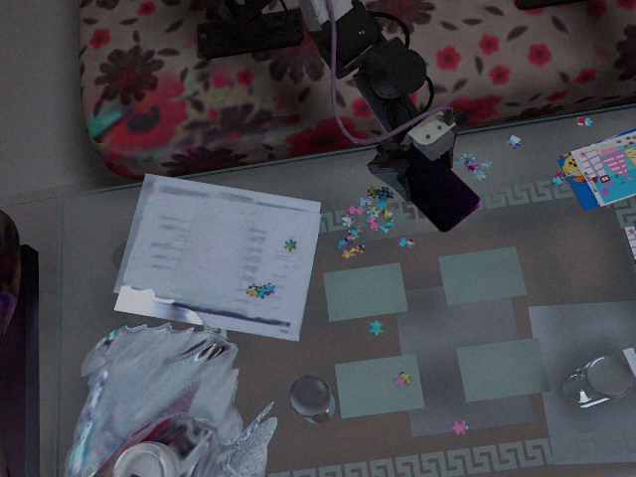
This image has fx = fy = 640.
Give me the depth of the spot at pixel [315, 222]. [centimeters] Leave out the unit.
Answer:
104.0
Compute the norm of the vector from the white printed paper sheet at pixel [236, 241] to the clear jar at pixel [576, 395]. [centimeters] Leave out the unit.
Answer:
55.5
What depth would a depth sensor at the camera report for the spot at pixel [302, 225]? [centimeters] Leave out the unit.
Answer:
104.1
